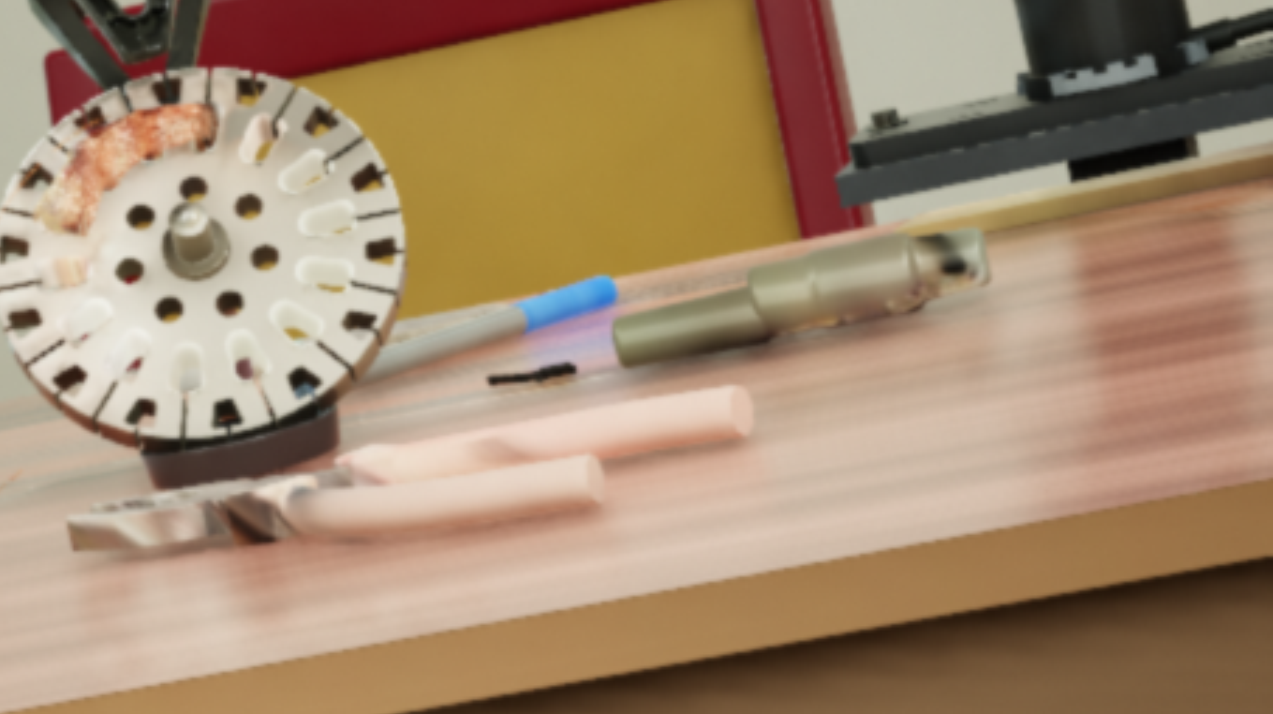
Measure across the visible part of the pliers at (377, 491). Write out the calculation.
Real size ~ 20.1 cm
Endpoints: (70, 544), (749, 429)
Size in the image = sqrt((749 - 70)**2 + (544 - 429)**2) = 689 px
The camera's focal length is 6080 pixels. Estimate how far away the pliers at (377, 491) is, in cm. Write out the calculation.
Distance = focal length * real size / size in the image = 6080 * 20.1 / 689 = 177.4 cm
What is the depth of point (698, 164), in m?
2.76
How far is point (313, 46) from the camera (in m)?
2.81
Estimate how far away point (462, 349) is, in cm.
201.4
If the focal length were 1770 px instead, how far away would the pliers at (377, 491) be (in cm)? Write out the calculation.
Distance = focal length * real size / size in the image = 1770 * 20.1 / 689 = 51.6 cm
